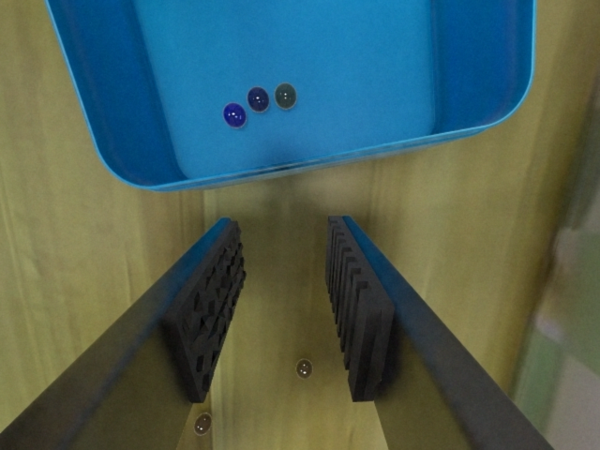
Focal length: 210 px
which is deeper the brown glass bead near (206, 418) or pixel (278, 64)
the brown glass bead near (206, 418)

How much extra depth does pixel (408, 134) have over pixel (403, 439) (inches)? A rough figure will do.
5 in

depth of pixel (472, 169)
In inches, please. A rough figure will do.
6 in

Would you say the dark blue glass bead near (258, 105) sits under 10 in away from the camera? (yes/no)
yes

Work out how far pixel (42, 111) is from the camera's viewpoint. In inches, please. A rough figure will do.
6 in

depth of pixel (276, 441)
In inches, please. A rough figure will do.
8 in

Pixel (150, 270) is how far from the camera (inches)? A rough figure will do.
7 in

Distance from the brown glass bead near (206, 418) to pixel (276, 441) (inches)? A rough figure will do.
3 in

